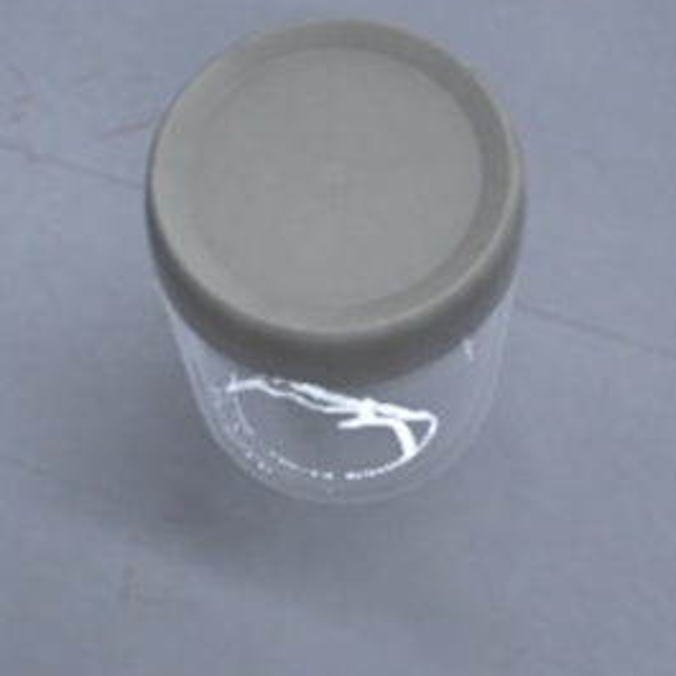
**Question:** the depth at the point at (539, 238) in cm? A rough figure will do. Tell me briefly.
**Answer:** Looks like 42 cm.

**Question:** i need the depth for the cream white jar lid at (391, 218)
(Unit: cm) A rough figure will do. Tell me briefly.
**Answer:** 31 cm.

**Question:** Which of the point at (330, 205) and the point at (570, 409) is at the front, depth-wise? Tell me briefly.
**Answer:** That would be the point at (330, 205).

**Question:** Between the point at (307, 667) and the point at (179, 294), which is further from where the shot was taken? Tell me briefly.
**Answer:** The point at (307, 667) is farther.

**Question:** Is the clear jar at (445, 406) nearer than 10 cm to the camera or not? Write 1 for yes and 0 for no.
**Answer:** 0

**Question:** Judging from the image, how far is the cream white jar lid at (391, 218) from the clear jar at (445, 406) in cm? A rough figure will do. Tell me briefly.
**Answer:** It's about 6 cm.

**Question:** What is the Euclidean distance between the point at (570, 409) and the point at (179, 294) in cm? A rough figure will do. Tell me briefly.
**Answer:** Looks like 14 cm.

